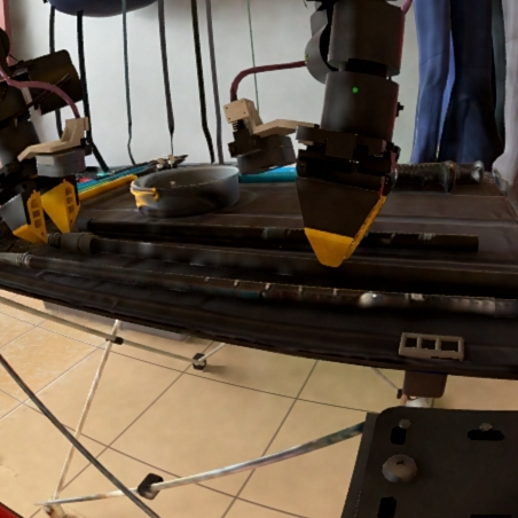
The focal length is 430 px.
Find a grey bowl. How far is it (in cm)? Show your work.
Location: (150, 196)
Endpoints: (136, 199), (238, 184)
Apparent size = sqrt((238 - 136)^2 + (199 - 184)^2) = 103 px
Actual size: about 13.9 cm
Depth = focal length * actual size / apparent size = 430 * 13.9 / 103 = 58.0 cm
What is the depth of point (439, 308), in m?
0.254
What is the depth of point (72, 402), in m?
0.945
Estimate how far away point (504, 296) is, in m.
0.264
